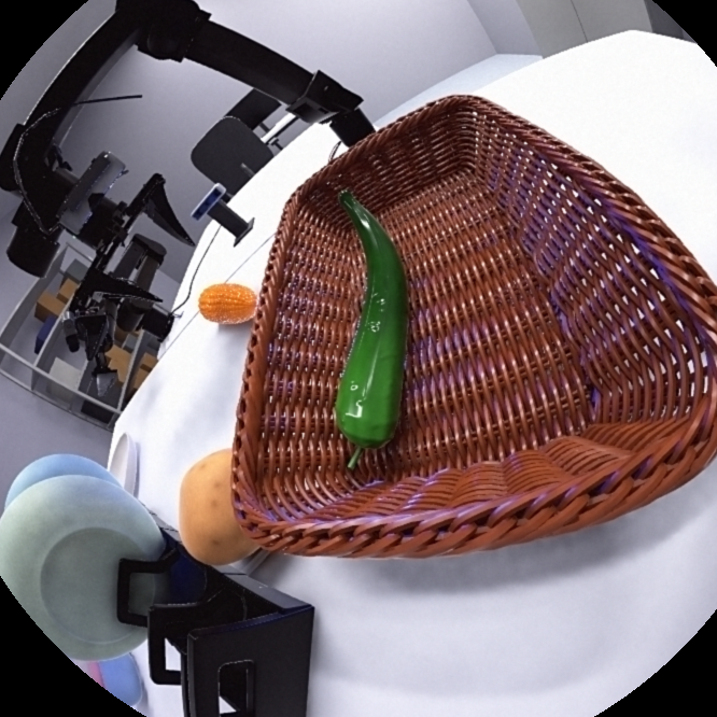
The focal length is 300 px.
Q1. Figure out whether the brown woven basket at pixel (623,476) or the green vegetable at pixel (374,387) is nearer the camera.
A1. It looks like the brown woven basket is nearer.

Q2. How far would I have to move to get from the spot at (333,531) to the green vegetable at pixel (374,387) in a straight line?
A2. Around 6.8 cm, point to point.

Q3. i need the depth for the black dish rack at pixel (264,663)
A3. It's roughly 9.7 cm from the lens.

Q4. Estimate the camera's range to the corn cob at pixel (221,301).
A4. 31.4 cm.

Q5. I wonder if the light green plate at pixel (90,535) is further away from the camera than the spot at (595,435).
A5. yes

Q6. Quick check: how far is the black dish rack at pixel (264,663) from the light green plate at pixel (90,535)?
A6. Best guess: 16.8 cm.

